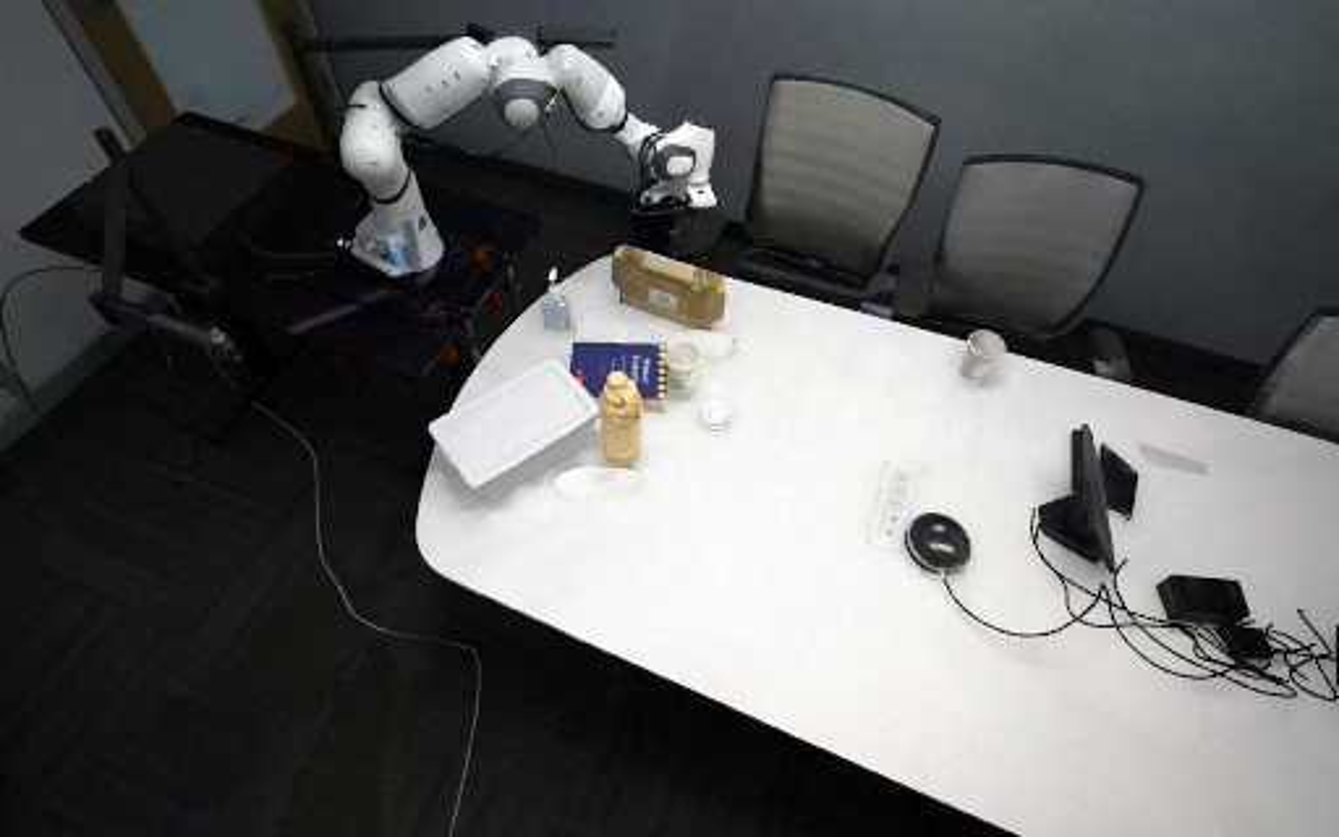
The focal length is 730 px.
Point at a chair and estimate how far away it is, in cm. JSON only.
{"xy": [1026, 226], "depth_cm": 217.2}
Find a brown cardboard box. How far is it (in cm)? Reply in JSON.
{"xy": [704, 302], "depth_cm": 184.6}
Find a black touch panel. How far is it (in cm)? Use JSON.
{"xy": [1065, 519], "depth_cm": 160.7}
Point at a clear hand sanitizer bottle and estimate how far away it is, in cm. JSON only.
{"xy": [563, 323], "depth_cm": 189.7}
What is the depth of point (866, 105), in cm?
207.7
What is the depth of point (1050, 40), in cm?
224.2
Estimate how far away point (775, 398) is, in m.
1.82
